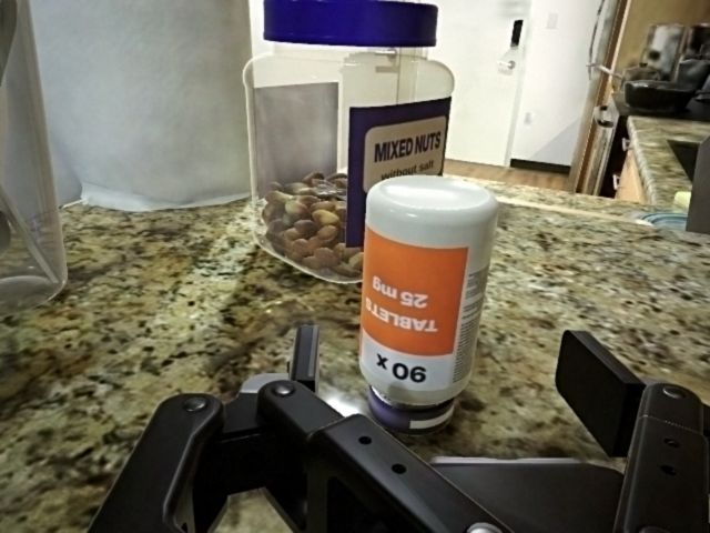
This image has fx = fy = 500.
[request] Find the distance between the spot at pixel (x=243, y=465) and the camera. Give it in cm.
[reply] Approximately 10.9 cm.
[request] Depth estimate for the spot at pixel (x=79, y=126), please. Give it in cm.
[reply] I'd estimate 43.2 cm.
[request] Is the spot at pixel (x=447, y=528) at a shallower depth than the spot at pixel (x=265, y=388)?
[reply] yes
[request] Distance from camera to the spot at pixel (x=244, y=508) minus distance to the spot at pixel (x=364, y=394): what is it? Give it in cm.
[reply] Roughly -5.8 cm.
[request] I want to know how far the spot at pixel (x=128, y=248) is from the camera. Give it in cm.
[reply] Estimated at 38.3 cm.
